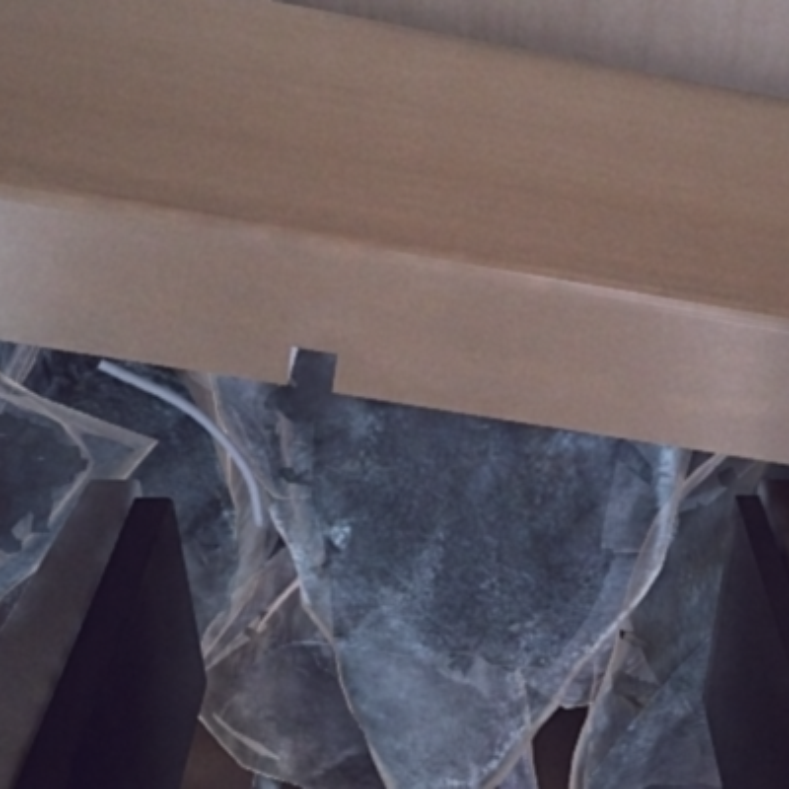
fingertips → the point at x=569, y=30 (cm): 7.8
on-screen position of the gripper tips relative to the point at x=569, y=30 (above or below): below
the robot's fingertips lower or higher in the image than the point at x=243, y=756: higher
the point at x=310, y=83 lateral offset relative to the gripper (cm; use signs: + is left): +1.4
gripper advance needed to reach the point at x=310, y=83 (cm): 3.4
